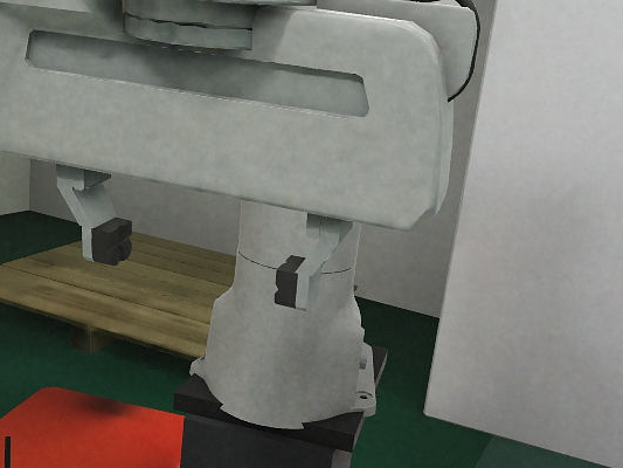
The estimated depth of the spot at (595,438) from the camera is 1.97 meters.
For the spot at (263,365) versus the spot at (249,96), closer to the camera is the spot at (249,96).
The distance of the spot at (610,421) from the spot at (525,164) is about 0.76 meters.
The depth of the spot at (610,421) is 1.95 meters.
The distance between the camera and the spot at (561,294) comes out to 1.93 meters.
